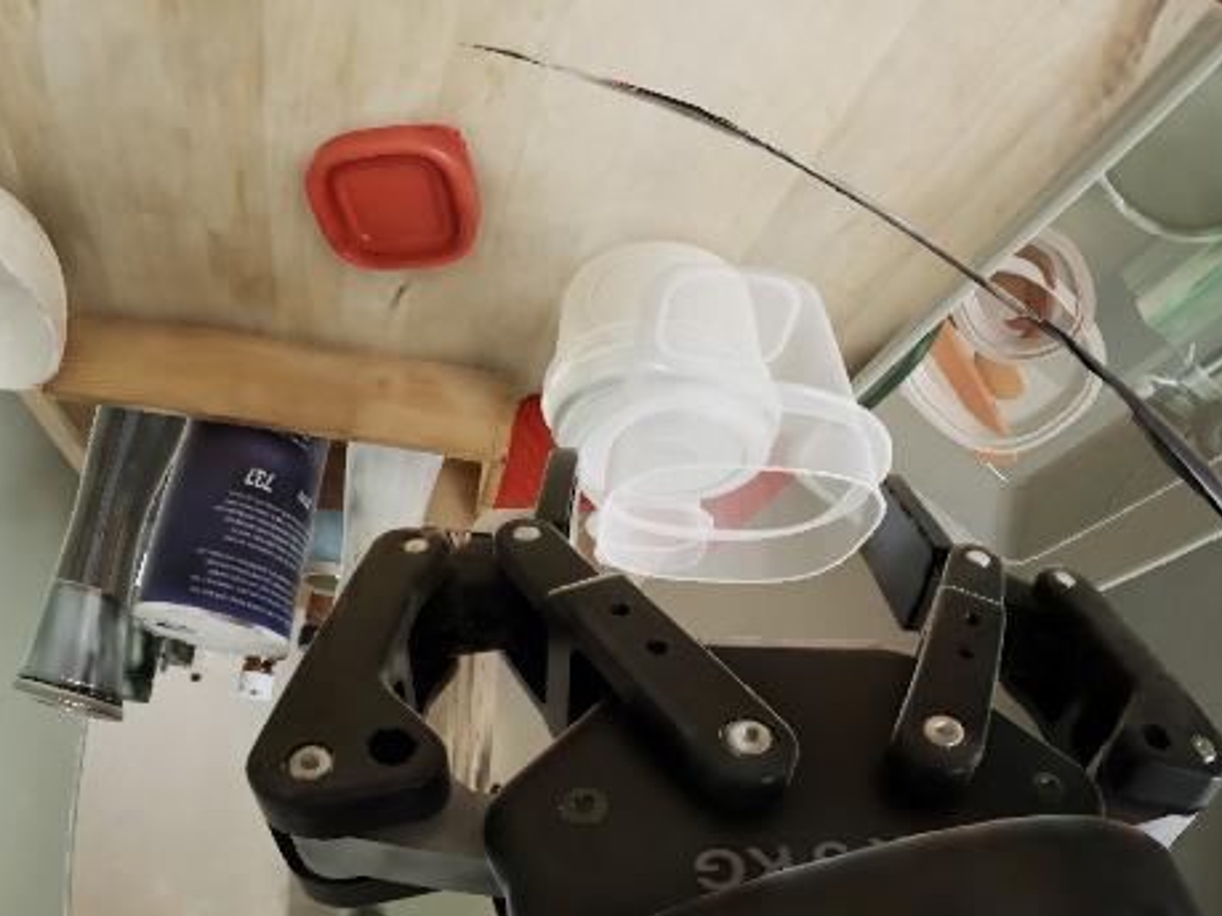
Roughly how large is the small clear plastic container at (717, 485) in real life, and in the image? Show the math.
True span ≈ 8.2 cm
Edge pixels: (733, 266), (733, 583)
Apparent span = 583 - 266 = 317 px
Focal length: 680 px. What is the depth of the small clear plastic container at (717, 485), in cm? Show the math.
Depth = focal length × true span / apparent span = 680 × 8.2 / 317 = 17.6 cm
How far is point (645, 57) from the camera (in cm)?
18.6
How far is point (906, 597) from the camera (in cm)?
13.5
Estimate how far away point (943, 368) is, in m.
0.376
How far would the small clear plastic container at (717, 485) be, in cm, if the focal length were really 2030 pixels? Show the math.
Depth = focal length × true span / apparent span = 2030 × 8.2 / 317 = 52.5 cm
